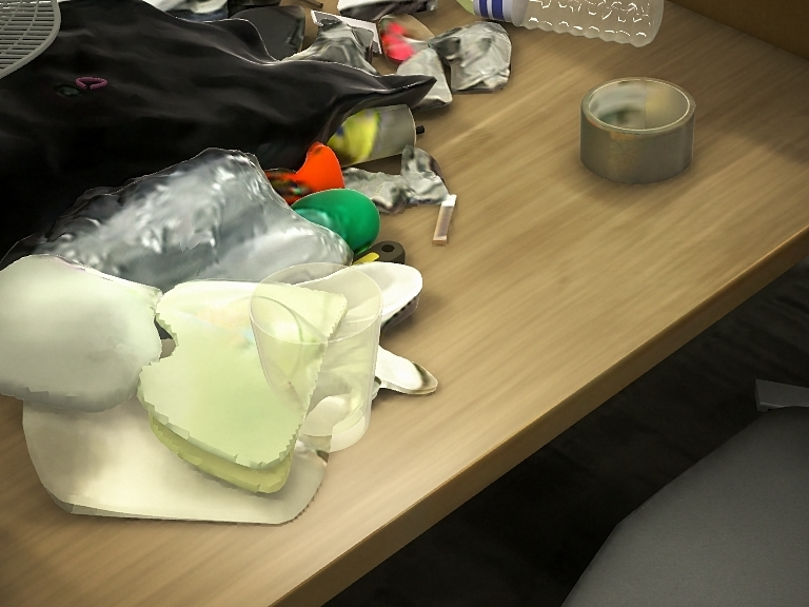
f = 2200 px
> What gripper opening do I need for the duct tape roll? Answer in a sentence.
A grasp on the duct tape roll requires a jaw opening of about 0.09 meters.
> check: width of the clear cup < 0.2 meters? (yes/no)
yes
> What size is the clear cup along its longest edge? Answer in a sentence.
Based on the photo, the length of the clear cup is estimated at 0.12 meters.
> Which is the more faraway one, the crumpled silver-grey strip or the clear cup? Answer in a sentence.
As for the crumpled silver-grey strip and the clear cup, the farther away is the crumpled silver-grey strip.
